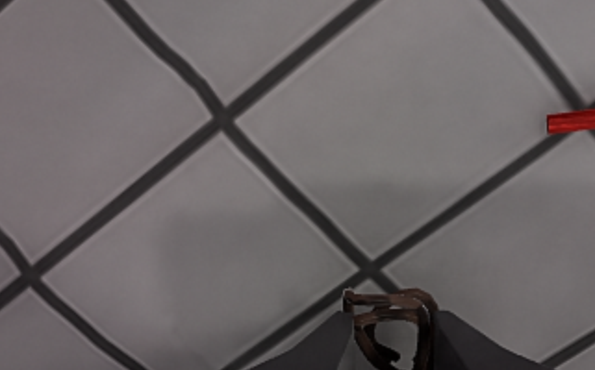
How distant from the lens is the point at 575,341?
200mm

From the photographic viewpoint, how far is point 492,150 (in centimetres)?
18.2

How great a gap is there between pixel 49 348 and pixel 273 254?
46 millimetres

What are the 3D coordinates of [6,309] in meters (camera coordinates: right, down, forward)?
(-0.052, 0.023, 0.199)

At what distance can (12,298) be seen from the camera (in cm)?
19.8

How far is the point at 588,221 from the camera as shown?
0.190 m

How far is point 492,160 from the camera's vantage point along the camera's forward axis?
0.600 feet

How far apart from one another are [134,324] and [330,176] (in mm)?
47

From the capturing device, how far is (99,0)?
17.6 cm

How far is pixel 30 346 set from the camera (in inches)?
7.98

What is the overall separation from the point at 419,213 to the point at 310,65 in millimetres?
33

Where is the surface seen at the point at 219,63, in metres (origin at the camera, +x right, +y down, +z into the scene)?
(-0.013, -0.020, 0.181)

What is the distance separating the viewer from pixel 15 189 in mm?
192

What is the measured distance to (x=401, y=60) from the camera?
17.4 cm

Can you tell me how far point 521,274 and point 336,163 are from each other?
0.041 m

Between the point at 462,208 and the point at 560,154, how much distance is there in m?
0.019

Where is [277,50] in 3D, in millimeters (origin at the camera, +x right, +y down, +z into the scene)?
(-3, -22, 178)
